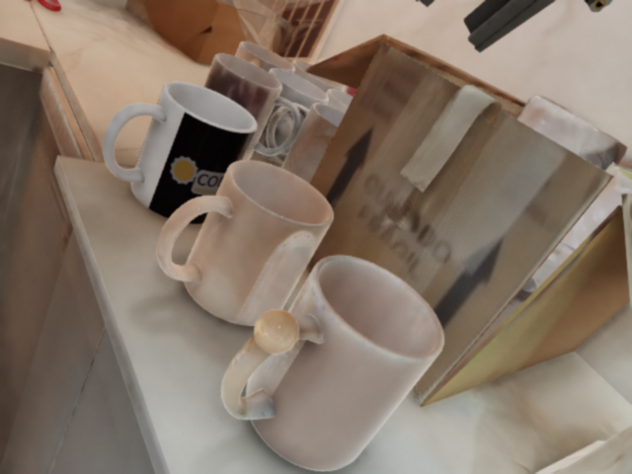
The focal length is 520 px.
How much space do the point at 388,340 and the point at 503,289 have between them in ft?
0.28

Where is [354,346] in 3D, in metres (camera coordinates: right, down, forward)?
(0.018, 0.053, 0.252)

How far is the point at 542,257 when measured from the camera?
32.6 centimetres

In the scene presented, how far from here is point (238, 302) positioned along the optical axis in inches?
13.97

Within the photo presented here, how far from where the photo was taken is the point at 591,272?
36.4 centimetres

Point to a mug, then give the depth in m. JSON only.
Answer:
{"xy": [346, 331], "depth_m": 0.252}

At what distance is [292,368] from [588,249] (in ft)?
0.64

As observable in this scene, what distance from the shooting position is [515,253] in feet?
1.11

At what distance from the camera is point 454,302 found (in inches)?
14.49

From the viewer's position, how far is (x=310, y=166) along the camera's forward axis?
1.889ft

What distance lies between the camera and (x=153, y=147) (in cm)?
41.6

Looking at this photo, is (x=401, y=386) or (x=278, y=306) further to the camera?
(x=278, y=306)

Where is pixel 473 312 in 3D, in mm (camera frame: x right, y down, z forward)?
(108, 52, 358)

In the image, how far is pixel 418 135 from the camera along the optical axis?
391 mm

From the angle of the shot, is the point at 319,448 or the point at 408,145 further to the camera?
the point at 408,145

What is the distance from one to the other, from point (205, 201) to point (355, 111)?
17.4 cm

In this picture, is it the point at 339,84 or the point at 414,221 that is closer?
the point at 414,221

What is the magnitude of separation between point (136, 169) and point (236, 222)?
0.476 ft
